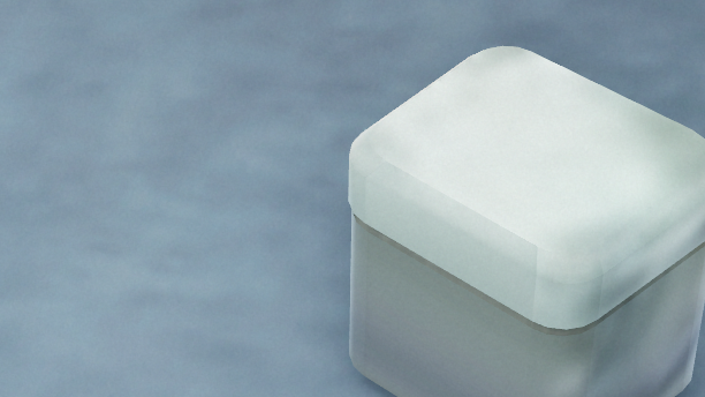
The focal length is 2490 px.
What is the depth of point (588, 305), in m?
0.241
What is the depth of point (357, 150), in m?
0.251
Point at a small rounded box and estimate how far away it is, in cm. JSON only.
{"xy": [513, 305], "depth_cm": 24.4}
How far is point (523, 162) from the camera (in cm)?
24.6
